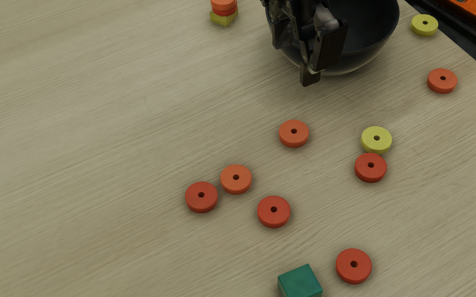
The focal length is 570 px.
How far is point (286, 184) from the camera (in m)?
0.650
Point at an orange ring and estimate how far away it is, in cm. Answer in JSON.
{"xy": [436, 78], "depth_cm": 72.5}
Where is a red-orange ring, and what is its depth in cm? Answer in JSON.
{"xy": [357, 273], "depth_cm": 57.2}
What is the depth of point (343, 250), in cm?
59.9
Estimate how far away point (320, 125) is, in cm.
70.0
